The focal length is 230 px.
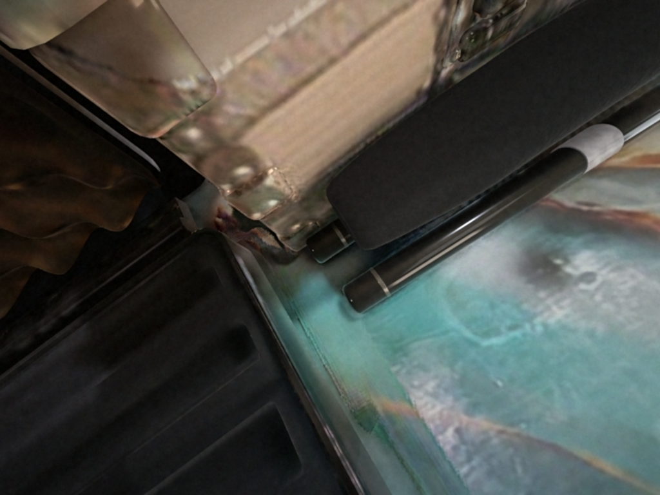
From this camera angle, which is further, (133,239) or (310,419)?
(133,239)

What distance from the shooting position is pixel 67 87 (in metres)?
0.130

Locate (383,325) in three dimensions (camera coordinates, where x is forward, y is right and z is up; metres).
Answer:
(0.152, 0.036, -0.051)

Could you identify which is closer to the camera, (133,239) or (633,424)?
(633,424)

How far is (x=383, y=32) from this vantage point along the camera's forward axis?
78mm

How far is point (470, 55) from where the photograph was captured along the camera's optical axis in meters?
0.097

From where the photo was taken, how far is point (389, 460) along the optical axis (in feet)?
0.429

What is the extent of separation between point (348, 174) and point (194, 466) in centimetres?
16.6

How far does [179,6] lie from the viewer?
0.050m

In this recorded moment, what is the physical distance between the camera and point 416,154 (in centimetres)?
10.2

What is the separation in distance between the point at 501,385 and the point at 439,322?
0.044 meters

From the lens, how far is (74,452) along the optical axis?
132 millimetres

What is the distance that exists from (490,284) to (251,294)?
0.477 feet

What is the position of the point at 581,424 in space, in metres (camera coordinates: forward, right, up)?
(0.117, 0.128, -0.091)

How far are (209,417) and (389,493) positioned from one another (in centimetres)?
9.6

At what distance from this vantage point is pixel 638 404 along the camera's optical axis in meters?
0.115

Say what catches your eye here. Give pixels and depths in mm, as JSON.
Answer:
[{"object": "black foam microphone", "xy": [514, 88], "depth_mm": 99}, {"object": "slim black microphone", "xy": [414, 256], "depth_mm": 139}]
